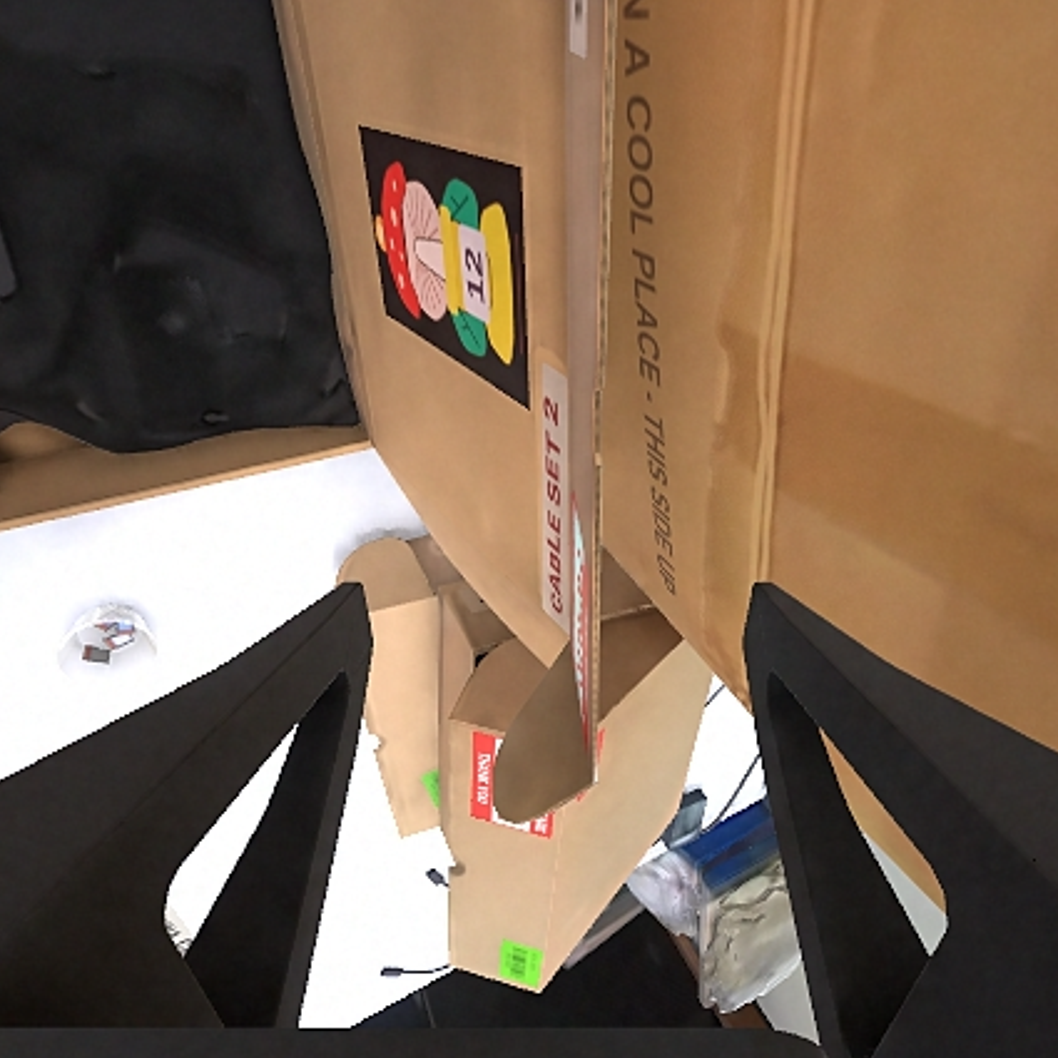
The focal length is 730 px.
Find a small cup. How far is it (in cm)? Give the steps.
Position in the image: (125, 665)
Edge pixels: (75, 685), (141, 619)
Apparent size = √((141 − 75)² + (685 − 619)²) = 93 px
Actual size ≈ 6.3 cm
Distance from the camera = focal length × actual size ÷ apparent size = 730 × 6.3 ÷ 93 = 49.5 cm
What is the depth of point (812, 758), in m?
0.105
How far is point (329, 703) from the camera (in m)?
0.110
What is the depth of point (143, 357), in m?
0.392
